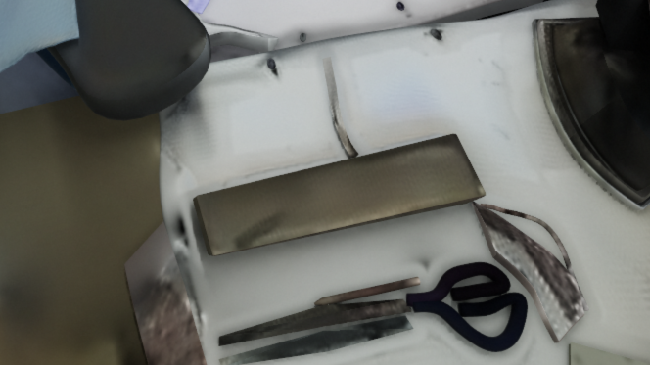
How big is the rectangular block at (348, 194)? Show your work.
Physical size: about 26.9 cm
Opposite edges: (201, 230), (471, 165)
Size in the image = sqrt((471 - 201)^2 + (230 - 165)^2) = 278 px
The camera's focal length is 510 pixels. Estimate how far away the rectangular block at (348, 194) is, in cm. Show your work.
Distance from the camera = focal length * physical size / size in the image = 510 * 26.9 / 278 = 49.3 cm
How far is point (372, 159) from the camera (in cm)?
50.4
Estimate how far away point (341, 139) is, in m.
0.548
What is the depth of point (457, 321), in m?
0.471
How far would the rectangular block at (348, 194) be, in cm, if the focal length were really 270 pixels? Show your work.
Distance from the camera = focal length * physical size / size in the image = 270 * 26.9 / 278 = 26.1 cm
